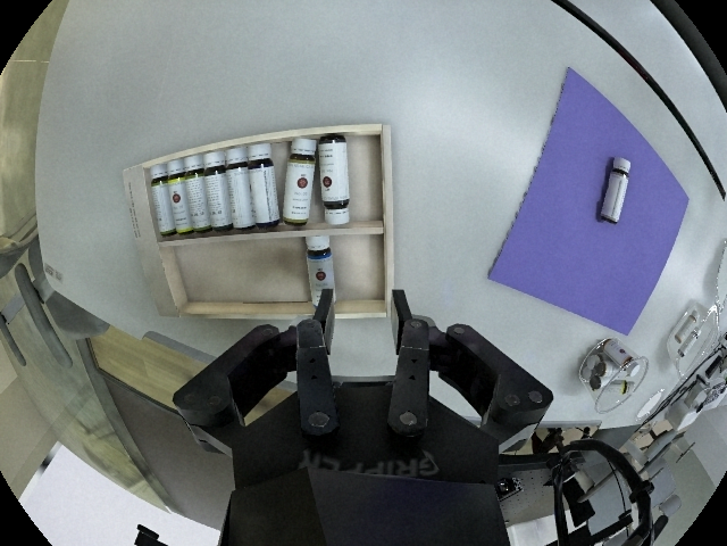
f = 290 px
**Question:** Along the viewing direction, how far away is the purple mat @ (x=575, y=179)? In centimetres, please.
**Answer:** 24.0

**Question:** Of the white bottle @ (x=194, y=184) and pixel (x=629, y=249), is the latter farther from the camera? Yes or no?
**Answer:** Yes

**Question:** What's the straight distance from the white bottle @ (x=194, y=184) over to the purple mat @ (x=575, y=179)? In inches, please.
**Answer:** 15.5

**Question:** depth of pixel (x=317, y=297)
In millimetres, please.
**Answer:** 275

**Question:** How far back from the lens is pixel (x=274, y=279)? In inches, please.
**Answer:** 11.6

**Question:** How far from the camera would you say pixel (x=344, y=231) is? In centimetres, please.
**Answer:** 24.8

